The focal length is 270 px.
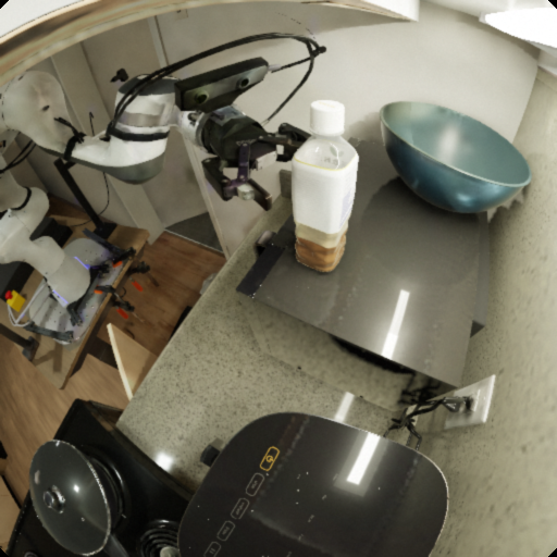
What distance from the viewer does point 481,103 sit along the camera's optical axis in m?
0.354

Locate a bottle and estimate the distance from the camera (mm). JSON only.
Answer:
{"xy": [333, 182], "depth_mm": 231}

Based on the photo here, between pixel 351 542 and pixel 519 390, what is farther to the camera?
pixel 519 390

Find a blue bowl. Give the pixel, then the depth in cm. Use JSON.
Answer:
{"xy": [454, 164], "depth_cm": 45.6}

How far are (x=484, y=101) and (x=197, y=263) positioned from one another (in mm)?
1824

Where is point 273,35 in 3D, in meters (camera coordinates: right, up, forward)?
(-0.005, 0.236, 0.183)

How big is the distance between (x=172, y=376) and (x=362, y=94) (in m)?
0.794

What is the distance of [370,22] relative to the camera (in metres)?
0.339

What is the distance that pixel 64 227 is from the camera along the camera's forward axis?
3.162 feet

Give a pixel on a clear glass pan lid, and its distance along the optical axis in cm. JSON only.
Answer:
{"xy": [76, 494], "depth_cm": 28.2}

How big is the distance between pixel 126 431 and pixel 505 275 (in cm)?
83.8

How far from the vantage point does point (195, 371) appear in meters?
0.572

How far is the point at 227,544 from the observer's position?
0.170m

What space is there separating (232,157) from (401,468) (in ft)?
1.302

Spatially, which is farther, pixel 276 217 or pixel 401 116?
pixel 276 217

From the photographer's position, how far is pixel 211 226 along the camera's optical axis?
2.039 meters

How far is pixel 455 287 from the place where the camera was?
326 millimetres

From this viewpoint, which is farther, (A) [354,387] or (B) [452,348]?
(A) [354,387]

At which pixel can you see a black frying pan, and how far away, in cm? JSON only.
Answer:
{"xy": [104, 480], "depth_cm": 34.1}

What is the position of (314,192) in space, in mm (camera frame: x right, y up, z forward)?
(36, 85, 250)

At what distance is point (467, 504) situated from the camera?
0.543 feet
